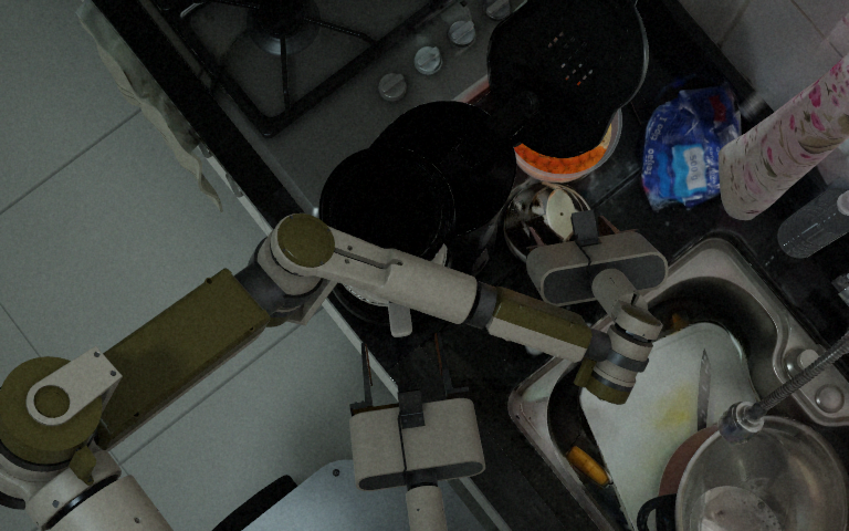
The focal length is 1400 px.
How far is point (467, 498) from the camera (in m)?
2.75
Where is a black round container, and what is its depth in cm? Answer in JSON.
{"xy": [360, 201], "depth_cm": 167.7}
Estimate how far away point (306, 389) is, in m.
2.79
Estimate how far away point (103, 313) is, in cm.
281.5
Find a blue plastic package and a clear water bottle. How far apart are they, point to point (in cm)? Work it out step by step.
Blue plastic package: pixel (681, 163), depth ≈ 192.9 cm
Clear water bottle: pixel (794, 236), depth ≈ 186.1 cm
Offset across the image ≈ 17.1 cm
Depth offset = 192.9 − 186.1 = 6.8 cm
Distance = √(offset across the image² + depth offset²) = √(17.1² + 6.8²) = 18.4 cm
